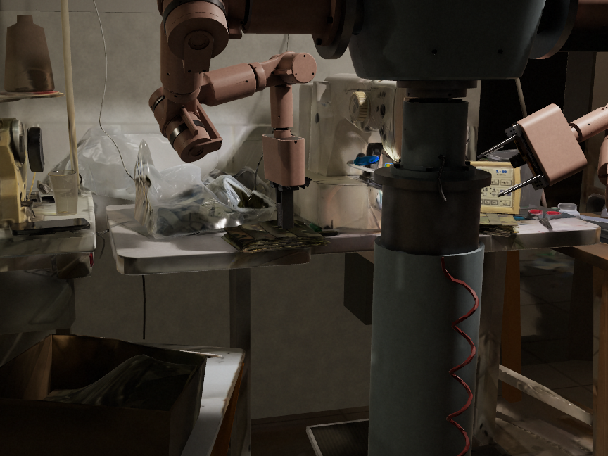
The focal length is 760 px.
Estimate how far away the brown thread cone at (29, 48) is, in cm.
157.9
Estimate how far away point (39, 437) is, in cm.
116.4
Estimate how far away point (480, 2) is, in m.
1.08
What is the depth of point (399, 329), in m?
1.21
